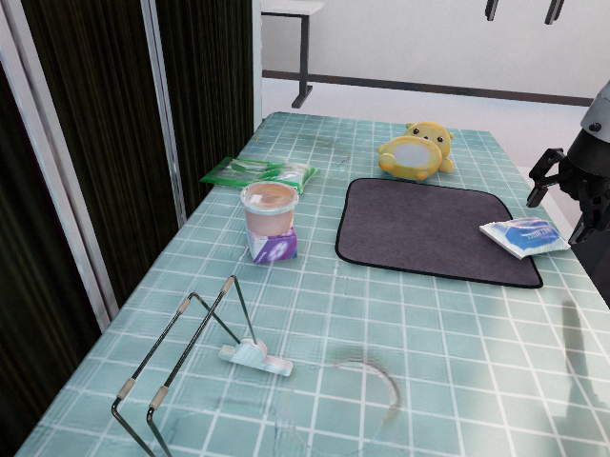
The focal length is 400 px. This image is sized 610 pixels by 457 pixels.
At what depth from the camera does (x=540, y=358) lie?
0.476m

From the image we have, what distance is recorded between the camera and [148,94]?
0.956 meters

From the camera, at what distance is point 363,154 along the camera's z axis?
95.7cm

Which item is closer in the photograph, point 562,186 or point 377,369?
point 377,369

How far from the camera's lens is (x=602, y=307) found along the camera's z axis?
0.552 m

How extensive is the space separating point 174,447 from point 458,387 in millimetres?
298

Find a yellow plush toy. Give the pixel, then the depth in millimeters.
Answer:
[416, 164], 802 millimeters

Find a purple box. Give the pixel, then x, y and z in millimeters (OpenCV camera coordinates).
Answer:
[266, 248], at (-57, 30, 587)

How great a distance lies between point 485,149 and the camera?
3.325 feet

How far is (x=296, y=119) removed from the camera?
1.147 metres

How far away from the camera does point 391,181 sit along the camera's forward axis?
0.835m

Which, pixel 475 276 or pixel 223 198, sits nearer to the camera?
pixel 475 276

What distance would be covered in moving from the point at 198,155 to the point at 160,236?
0.317 metres

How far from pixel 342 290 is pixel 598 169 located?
39.1 cm

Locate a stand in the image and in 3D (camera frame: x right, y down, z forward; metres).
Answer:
(252,351), at (-0.057, 0.133, 0.433)

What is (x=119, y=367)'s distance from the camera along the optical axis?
1.452ft

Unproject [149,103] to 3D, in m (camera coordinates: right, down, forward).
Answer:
(-0.375, -0.302, 0.965)

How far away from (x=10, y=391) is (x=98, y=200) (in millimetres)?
345

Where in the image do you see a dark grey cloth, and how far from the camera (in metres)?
(440, 233), 0.680 metres

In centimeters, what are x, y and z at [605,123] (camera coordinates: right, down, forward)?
(39.2, -13.7, 52.2)

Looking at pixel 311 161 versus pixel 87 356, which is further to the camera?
pixel 311 161
